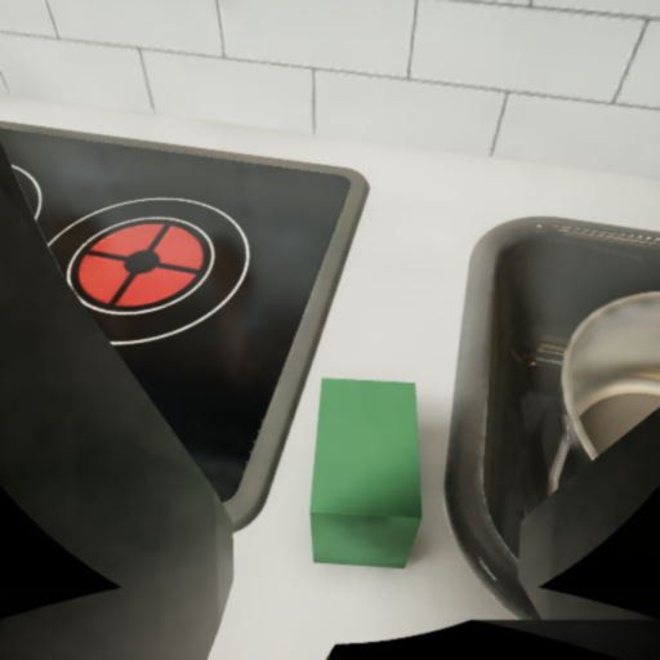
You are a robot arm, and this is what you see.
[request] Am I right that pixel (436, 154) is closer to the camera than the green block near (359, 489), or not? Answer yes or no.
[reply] No
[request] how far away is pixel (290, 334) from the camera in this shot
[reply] Approx. 8.0 inches
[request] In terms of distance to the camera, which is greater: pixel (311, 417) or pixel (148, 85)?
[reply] Pixel (148, 85)
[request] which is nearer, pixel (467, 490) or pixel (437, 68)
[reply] Pixel (467, 490)
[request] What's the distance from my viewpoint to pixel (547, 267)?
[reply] Approx. 10.0 inches
